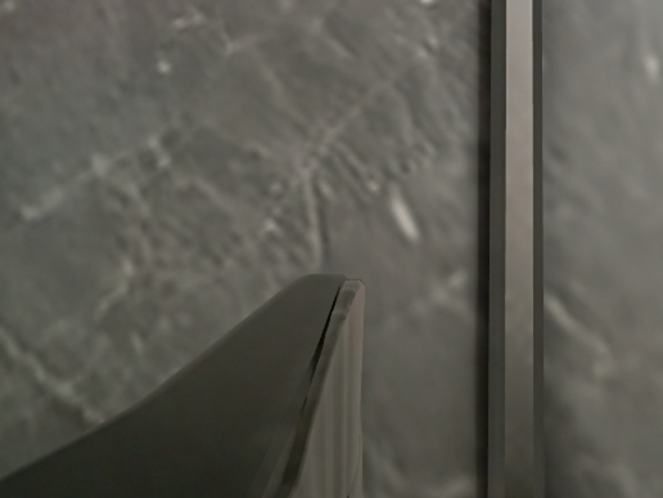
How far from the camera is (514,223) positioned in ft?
0.346

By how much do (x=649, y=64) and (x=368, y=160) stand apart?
0.102ft

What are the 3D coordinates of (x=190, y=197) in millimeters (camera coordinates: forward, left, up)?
(112, 14, 5)

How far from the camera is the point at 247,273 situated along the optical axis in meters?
0.110

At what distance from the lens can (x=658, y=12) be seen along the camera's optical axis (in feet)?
0.378

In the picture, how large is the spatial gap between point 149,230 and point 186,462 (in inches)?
2.80

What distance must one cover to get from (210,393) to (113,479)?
0.011m

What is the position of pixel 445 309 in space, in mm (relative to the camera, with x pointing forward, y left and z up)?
(108, -11, -6)

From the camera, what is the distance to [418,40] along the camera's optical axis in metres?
0.115

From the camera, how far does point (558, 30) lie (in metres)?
0.115

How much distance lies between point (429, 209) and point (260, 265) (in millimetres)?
18

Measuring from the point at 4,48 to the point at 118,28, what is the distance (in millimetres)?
12

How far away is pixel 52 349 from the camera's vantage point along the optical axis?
10.9 cm

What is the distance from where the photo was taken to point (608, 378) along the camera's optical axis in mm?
106

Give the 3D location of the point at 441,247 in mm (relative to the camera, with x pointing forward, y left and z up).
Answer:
(110, -11, 0)

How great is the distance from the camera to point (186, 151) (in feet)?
0.372

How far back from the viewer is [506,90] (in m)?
0.109
